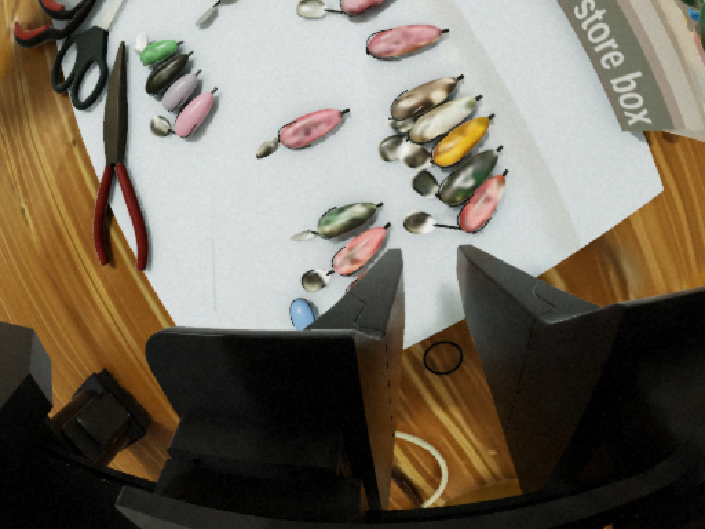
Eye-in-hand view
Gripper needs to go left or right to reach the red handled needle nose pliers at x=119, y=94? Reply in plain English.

Going by the photo, left.

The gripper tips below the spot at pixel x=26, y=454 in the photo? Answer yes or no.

No.

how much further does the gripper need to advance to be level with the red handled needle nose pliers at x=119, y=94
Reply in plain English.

96 millimetres from the fingertips.

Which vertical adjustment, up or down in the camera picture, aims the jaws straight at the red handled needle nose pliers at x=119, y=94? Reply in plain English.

Needs to go up.

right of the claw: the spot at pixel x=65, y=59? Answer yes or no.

No

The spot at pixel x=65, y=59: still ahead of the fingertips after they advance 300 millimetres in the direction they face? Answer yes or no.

No

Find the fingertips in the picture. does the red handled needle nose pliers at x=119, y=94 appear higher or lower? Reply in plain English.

The red handled needle nose pliers at x=119, y=94 is higher in the picture.

